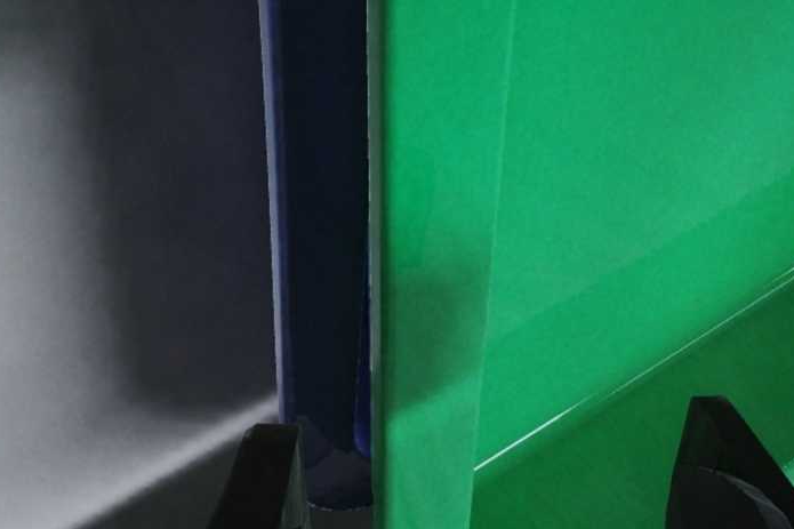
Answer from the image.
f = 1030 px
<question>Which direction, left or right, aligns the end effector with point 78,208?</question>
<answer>Point 78,208? left.</answer>
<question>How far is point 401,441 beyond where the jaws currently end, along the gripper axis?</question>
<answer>0.5 inches more.</answer>
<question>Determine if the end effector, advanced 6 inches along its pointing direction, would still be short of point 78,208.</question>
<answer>no</answer>
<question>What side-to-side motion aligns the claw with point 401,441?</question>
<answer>Roughly 0.2 inches to the left for point 401,441.</answer>
